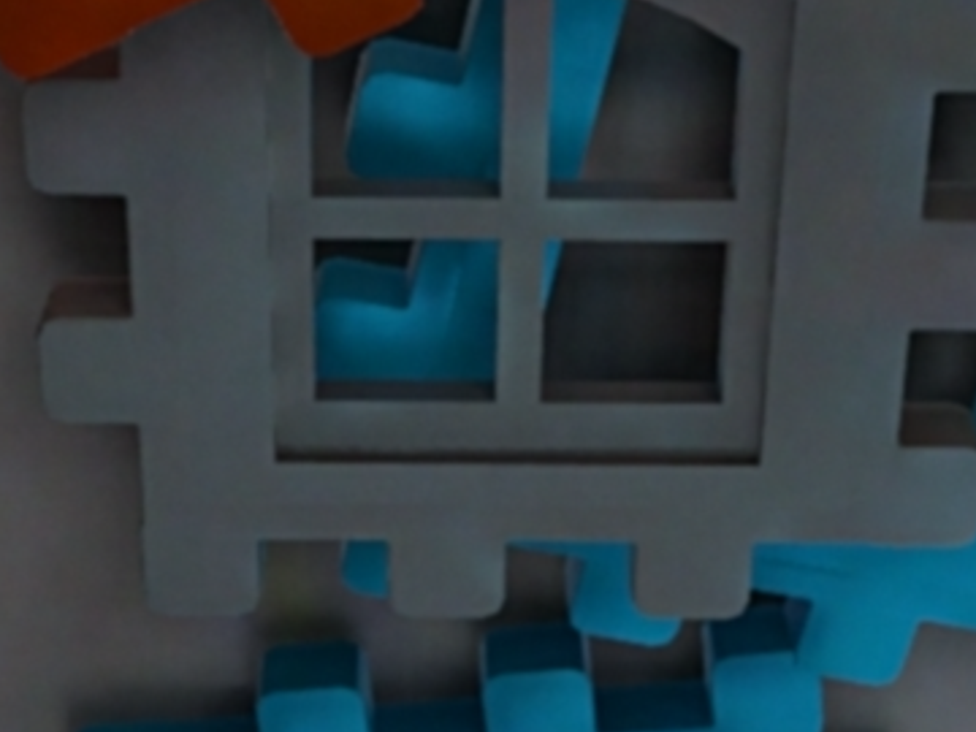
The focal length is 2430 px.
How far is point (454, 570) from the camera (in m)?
0.142
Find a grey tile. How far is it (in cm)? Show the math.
Position in the image: (492, 464)
Edge pixels: (40, 403), (929, 128)
Apparent size = sqrt((929 - 40)^2 + (403 - 128)^2) = 931 px
Real size: about 5.1 cm
Distance = focal length * real size / apparent size = 2430 * 5.1 / 931 = 13.3 cm
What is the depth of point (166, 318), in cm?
13.5
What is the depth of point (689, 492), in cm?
13.9
